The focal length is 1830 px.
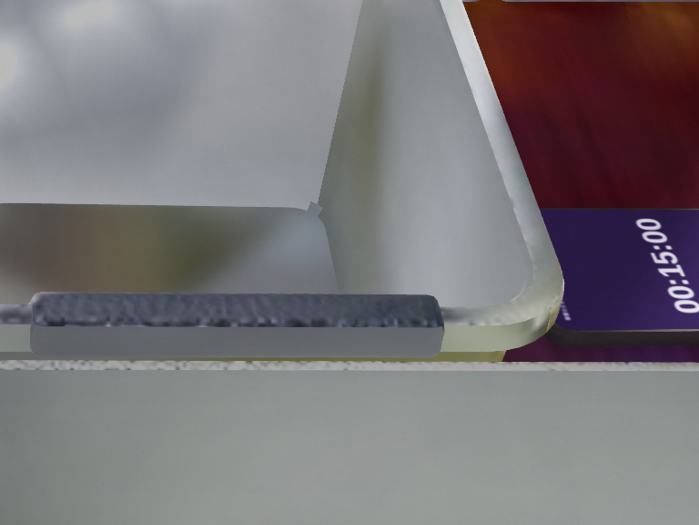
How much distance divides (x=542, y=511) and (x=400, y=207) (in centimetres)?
15.1

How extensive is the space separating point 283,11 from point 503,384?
0.243 m

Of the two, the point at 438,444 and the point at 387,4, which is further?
the point at 387,4

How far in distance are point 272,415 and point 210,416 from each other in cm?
1.4

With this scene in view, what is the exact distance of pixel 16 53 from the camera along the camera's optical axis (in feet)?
2.038

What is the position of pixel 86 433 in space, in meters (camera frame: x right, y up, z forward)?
(-0.059, -0.039, 0.412)

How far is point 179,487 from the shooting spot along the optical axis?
42.6 centimetres

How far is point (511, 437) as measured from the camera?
0.432 metres

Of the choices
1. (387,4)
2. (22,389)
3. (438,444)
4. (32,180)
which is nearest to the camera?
(22,389)

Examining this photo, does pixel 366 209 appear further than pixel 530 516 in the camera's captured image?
Yes

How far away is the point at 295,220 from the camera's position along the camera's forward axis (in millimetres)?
665

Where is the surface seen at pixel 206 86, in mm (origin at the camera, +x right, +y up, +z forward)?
(-50, 62, 639)

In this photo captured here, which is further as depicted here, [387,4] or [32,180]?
[32,180]

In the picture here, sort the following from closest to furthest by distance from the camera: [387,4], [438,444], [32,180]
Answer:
[438,444] < [387,4] < [32,180]

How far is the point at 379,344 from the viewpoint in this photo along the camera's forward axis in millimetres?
432

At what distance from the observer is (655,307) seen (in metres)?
0.653

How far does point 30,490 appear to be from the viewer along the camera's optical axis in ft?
1.379

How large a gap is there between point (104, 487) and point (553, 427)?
0.349 ft

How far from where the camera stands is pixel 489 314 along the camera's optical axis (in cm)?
43.9

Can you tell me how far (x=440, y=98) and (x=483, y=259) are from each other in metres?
0.071

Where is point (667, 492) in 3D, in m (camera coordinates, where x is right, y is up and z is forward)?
(0.079, -0.057, 0.451)

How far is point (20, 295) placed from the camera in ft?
2.008

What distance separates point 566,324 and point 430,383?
0.747 ft
